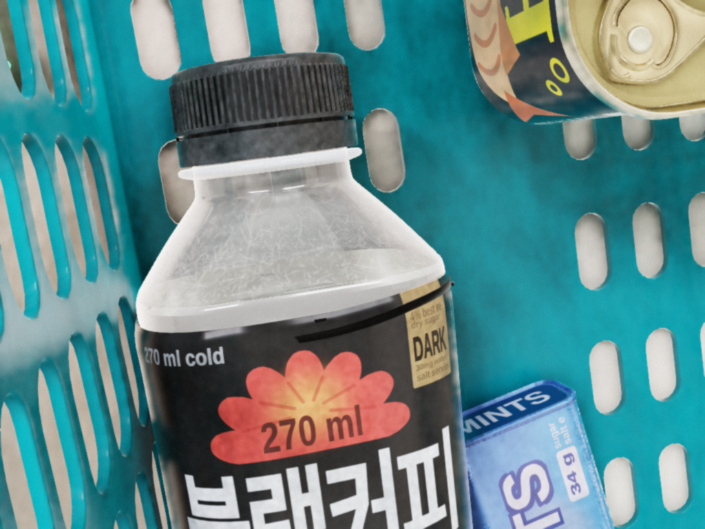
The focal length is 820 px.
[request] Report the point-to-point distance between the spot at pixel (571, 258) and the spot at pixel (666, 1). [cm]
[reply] 10.7 cm
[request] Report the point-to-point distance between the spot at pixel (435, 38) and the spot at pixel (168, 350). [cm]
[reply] 11.5 cm
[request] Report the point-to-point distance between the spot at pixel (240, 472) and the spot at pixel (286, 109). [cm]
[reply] 6.9 cm
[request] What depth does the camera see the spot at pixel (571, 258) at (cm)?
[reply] 23.3 cm
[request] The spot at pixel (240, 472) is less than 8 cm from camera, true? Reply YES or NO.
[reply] NO
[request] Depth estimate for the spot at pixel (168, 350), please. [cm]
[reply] 15.2 cm
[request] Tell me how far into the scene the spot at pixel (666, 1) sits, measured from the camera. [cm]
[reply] 13.6 cm
